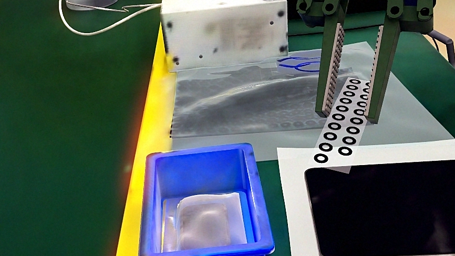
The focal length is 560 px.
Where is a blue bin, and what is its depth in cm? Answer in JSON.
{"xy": [178, 184], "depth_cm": 53.9}
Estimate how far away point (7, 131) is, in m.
0.72
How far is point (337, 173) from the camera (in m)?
0.53
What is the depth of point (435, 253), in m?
0.43
